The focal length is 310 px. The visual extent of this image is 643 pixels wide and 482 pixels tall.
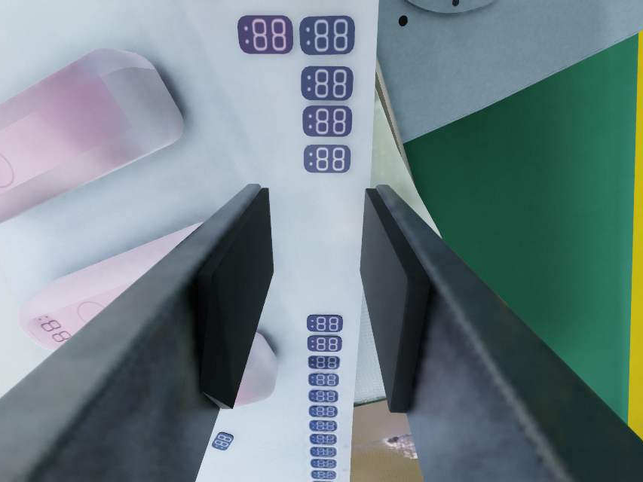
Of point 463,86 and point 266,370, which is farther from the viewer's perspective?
point 463,86

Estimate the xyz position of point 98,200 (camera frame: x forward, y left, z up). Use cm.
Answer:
(12.8, 9.3, 1.7)

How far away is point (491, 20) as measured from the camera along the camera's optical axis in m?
0.42

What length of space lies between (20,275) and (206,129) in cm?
11.9

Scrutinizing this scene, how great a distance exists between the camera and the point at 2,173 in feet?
0.32

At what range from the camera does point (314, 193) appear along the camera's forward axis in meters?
0.12

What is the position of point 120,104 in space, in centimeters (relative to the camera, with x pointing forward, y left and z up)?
(8.9, 5.8, 4.0)

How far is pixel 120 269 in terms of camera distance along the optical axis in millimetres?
116

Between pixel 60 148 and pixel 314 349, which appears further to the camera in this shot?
pixel 314 349

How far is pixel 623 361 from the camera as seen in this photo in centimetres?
117.9

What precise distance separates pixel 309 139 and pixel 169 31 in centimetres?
5.7

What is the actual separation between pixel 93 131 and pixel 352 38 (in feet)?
0.28

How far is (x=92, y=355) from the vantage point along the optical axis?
29 millimetres

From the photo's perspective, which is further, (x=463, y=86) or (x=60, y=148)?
(x=463, y=86)

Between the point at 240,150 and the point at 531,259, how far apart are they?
3.663ft

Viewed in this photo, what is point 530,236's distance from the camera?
0.95 metres

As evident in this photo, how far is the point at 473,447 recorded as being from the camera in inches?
1.21
